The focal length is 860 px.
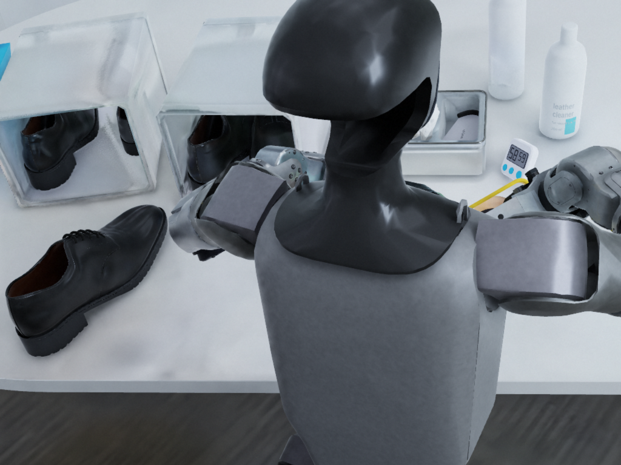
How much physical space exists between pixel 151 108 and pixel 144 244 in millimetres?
315

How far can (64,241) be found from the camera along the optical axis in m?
1.177

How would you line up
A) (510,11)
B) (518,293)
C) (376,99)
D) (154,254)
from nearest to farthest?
(376,99), (518,293), (154,254), (510,11)

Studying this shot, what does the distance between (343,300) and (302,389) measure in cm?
12.9

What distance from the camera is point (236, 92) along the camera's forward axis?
1.282m

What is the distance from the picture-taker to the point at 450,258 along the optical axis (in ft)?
2.173

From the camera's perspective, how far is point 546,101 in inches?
53.09

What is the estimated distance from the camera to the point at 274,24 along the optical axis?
1423 millimetres

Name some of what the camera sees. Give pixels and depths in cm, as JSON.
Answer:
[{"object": "black leather shoe", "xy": [91, 282], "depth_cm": 119.3}, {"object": "white bottle", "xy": [503, 39], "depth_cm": 140.7}]

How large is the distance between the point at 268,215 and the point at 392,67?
0.721ft

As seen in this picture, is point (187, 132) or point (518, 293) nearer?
point (518, 293)

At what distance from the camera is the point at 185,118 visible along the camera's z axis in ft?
4.522

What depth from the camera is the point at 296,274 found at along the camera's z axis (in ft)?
2.343

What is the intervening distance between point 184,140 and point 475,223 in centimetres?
77.4

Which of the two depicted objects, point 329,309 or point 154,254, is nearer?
point 329,309

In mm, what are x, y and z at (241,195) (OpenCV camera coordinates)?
(-62, -34, 777)

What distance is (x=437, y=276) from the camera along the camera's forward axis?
660mm

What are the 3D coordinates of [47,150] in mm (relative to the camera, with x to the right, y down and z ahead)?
(-431, -135, 1411)
